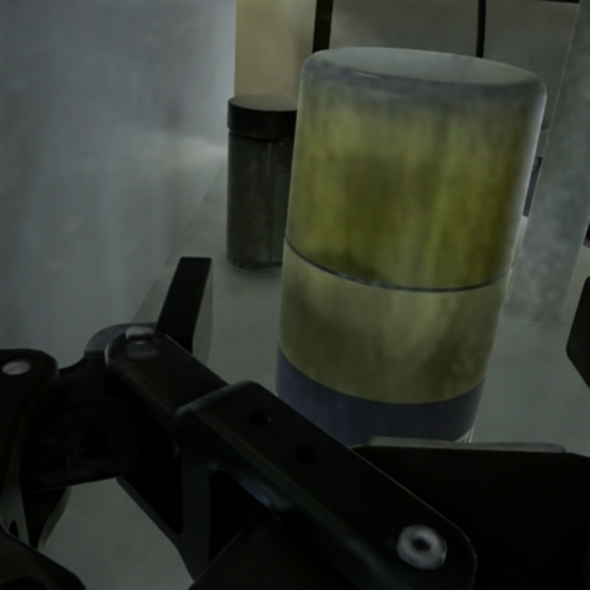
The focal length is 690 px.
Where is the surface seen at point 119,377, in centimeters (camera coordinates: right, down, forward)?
(-2.8, 1.3, 10.8)

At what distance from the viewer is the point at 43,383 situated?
4.00 inches

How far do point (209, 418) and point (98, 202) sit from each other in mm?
200

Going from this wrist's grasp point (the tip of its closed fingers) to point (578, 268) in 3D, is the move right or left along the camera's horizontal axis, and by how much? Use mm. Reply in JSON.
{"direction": "right", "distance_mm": 157}

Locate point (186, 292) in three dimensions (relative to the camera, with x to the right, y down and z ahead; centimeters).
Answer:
(-2.1, 0.0, 13.5)

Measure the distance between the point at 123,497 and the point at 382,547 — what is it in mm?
178

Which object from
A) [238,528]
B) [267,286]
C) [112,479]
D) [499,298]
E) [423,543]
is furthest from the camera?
[267,286]

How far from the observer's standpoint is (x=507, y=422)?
0.934 feet

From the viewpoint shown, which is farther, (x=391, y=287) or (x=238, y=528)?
(x=391, y=287)

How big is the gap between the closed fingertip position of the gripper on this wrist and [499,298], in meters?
0.029

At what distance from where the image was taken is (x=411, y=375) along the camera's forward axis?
0.504 feet

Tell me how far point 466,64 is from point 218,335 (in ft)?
0.679

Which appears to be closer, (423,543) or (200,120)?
(423,543)

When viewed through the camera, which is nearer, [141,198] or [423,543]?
[423,543]

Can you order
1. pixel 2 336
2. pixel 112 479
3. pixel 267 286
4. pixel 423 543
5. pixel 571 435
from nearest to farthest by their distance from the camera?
1. pixel 423 543
2. pixel 2 336
3. pixel 112 479
4. pixel 571 435
5. pixel 267 286

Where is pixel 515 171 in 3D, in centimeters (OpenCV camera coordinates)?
(4.5, -2.5, 14.0)

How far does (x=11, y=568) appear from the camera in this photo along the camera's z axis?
0.072 metres

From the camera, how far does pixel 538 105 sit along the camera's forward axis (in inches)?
5.39

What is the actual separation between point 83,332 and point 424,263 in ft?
0.554

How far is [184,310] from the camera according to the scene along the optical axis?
0.128 metres

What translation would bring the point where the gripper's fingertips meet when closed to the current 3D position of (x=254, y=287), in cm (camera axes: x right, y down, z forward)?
(-4.5, -0.1, 20.8)

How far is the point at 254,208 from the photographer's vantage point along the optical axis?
1.229 ft

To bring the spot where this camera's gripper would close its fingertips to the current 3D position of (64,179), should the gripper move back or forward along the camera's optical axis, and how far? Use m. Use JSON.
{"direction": "forward", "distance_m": 0.064}

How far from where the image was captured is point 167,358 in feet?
0.359

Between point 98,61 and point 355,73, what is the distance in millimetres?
158

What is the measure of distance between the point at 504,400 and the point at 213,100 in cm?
32.1

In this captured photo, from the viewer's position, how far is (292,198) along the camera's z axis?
0.515 ft
